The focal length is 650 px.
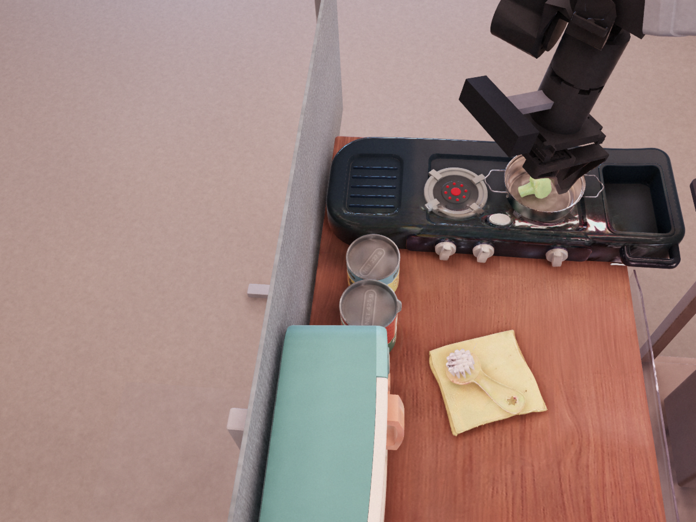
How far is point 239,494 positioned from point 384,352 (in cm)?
18.6

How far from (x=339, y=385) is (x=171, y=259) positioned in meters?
1.216

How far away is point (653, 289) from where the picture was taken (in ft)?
5.330

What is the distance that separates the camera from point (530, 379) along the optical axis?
0.748 m

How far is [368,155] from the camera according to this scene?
89.0 centimetres

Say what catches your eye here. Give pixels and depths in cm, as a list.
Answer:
- teal toy microwave (355, 422): 58.3 cm
- yellow brush (463, 367): 72.9 cm
- green toy broccoli (532, 187): 81.6 cm

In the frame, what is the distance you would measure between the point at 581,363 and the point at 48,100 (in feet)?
6.162

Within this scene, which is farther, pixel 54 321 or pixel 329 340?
pixel 54 321

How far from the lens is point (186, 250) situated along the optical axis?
5.692 ft

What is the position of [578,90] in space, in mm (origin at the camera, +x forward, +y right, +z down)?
(624, 220, -163)

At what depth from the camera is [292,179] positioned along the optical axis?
2.206ft

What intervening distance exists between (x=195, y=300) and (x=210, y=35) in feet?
3.322

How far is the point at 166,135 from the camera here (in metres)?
1.957

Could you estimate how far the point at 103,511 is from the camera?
4.557ft

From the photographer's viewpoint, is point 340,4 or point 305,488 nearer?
point 305,488

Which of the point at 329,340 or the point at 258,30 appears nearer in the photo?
the point at 329,340

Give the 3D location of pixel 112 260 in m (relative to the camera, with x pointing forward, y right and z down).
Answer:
(1.728, -0.621, -0.002)

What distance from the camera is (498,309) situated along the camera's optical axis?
80.8 cm
